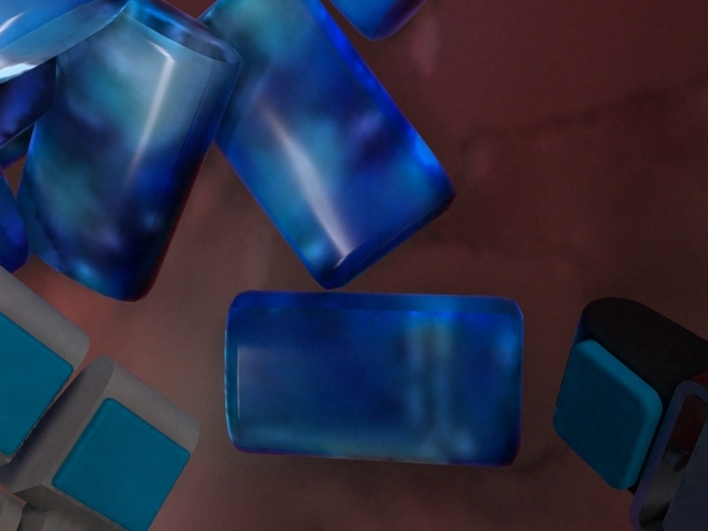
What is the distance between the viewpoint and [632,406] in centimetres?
13.0

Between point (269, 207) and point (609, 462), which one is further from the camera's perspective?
point (269, 207)

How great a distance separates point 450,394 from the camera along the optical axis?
0.544ft

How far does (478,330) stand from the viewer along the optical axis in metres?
0.165

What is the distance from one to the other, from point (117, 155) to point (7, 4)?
3.8 centimetres

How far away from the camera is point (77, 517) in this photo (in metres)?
0.153

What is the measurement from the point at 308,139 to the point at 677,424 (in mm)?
87

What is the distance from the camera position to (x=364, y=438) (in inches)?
6.74

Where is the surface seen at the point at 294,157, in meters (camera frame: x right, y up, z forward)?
(-0.012, 0.022, 0.167)

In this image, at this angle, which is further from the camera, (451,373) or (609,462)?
(451,373)

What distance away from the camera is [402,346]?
6.58 inches

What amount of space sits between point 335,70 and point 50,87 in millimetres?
57

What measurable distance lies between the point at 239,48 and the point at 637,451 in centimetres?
10.7

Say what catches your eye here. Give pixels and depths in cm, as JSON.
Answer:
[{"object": "small blue cylinder", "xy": [400, 377], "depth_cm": 16.7}]

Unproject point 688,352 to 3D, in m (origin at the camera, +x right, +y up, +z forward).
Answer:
(0.056, -0.015, 0.135)

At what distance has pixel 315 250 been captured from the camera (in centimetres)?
17.0

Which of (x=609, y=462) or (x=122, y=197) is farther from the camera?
(x=122, y=197)

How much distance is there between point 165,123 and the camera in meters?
0.158
